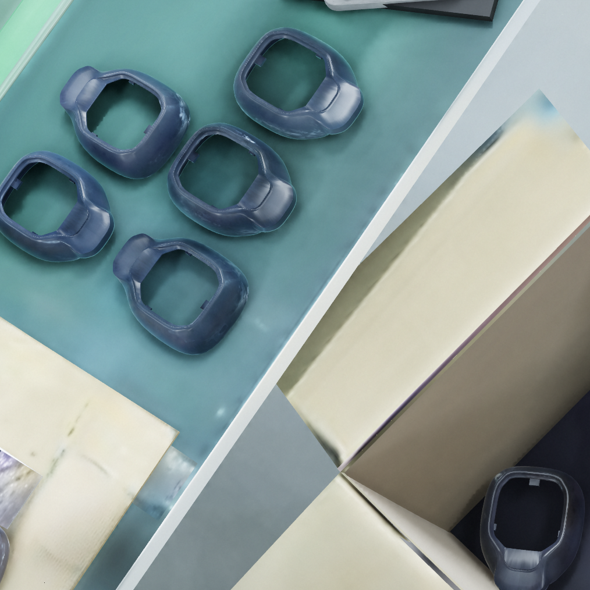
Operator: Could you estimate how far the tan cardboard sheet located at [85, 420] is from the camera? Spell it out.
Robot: one hundred ninety-nine centimetres
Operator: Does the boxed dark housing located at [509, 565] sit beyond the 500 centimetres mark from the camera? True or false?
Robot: false
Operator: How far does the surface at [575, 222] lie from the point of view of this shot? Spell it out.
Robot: one hundred eighty-nine centimetres
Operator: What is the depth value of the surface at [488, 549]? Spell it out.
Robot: two hundred four centimetres
